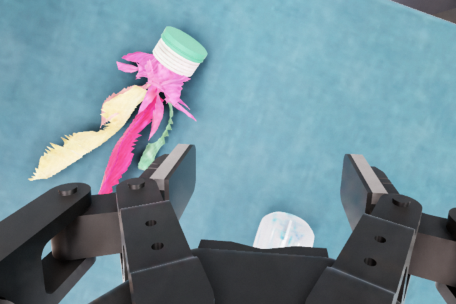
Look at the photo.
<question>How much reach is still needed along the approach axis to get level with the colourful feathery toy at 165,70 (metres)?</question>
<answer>0.146</answer>
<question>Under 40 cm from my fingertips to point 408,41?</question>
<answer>yep</answer>
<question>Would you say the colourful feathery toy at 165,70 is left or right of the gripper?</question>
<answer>left</answer>
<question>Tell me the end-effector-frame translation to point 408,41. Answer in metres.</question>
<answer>right 0.125, up 0.045, forward 0.193</answer>
